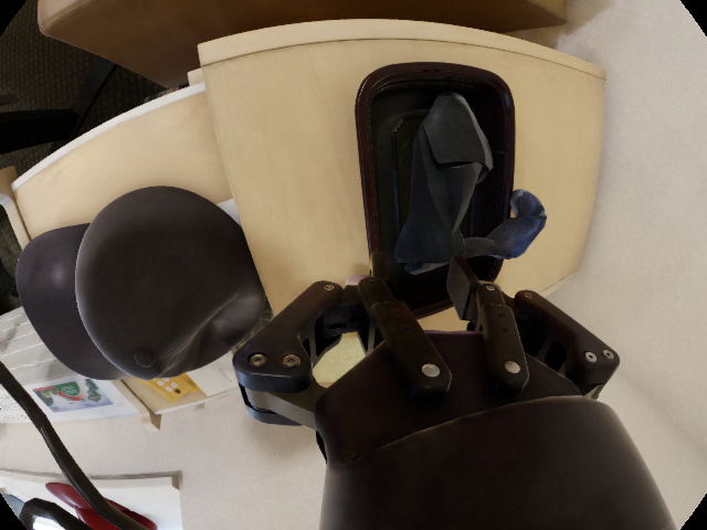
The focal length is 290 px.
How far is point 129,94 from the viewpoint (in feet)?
1.931

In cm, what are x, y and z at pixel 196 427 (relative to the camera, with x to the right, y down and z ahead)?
(-27.1, 28.0, 39.2)

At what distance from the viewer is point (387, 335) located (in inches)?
3.39

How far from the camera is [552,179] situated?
315 millimetres

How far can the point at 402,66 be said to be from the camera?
0.521 feet

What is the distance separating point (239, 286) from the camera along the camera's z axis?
24.1cm

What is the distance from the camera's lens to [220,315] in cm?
26.2

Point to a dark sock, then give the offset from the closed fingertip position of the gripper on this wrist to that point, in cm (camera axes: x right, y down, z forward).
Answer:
(420, 244), offset (2.0, -1.8, 7.0)

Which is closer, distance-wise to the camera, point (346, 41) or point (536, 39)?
point (346, 41)

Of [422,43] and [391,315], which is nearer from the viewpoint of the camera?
[391,315]

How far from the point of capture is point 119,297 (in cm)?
14.7

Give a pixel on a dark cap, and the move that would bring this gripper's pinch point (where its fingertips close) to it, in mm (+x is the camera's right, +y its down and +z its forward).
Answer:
(147, 288), offset (-171, 14, -14)

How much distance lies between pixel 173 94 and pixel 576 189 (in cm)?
52.0

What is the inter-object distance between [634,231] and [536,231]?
305 mm

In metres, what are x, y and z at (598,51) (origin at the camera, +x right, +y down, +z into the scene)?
(0.399, -0.349, 0.256)

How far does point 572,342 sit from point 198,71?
1.043 ft

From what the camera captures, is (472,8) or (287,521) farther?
(472,8)

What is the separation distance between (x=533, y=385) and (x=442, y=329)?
30.2 cm

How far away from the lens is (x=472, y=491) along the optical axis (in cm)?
2.7
